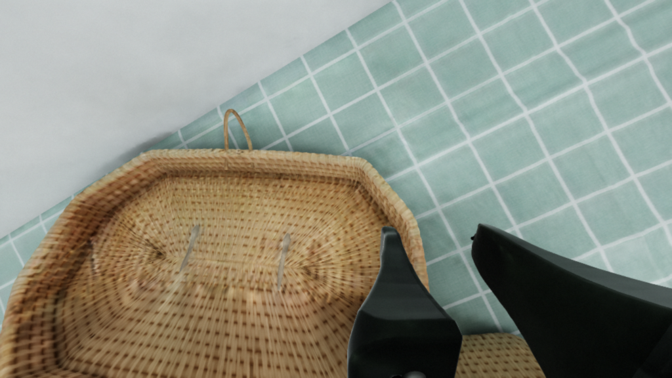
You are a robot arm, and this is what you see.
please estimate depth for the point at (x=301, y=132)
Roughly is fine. 21 centimetres
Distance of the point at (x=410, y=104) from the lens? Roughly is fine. 20 centimetres
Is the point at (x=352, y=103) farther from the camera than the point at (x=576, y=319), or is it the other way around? The point at (x=352, y=103)
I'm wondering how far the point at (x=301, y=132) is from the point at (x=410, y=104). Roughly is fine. 10 centimetres
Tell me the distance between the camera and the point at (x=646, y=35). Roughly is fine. 18 centimetres
